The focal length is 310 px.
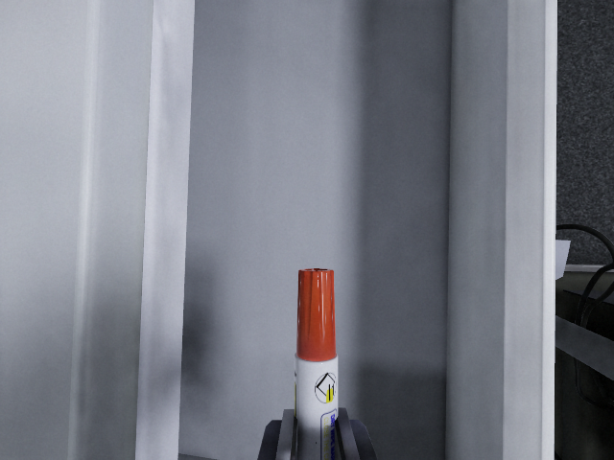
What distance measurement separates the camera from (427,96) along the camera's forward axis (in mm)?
289

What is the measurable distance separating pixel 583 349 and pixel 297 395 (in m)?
0.39

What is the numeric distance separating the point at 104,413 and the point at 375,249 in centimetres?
22.7

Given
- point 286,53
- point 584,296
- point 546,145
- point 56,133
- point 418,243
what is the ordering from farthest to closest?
point 584,296, point 286,53, point 418,243, point 546,145, point 56,133

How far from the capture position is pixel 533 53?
0.528 feet

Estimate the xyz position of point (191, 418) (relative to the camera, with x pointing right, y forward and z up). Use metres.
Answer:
(-0.118, 0.320, -0.192)

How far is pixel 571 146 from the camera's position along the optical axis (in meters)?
0.90

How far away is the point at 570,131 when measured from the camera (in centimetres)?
90.0

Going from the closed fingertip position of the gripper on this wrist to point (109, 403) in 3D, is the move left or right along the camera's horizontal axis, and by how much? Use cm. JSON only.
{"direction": "left", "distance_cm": 9.2}

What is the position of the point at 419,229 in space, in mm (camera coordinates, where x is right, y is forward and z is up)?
(103, 287, 0)

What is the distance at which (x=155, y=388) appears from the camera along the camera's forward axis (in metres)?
0.21

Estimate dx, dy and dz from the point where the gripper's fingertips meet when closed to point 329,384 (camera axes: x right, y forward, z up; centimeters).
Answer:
(0.5, -1.3, 2.7)

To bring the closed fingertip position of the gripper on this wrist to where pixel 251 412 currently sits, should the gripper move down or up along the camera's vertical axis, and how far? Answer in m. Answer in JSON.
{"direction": "down", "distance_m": 0.090}

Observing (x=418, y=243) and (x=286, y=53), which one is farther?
(x=286, y=53)

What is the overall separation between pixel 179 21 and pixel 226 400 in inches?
13.05

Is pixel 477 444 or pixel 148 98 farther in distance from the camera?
pixel 477 444

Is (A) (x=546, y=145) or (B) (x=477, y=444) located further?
(B) (x=477, y=444)

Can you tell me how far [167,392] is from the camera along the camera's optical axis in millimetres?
218

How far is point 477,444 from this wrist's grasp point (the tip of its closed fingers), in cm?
13.3

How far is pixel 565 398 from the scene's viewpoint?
68.5 cm

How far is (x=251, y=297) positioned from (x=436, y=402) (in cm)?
19.4

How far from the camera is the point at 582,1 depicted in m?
0.90

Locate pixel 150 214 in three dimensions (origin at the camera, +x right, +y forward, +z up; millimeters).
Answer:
(-98, 196, 10)

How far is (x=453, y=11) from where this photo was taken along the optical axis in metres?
0.28

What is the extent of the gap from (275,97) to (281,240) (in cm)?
14.3

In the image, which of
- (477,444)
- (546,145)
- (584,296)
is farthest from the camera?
(584,296)

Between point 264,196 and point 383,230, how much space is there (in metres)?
0.12
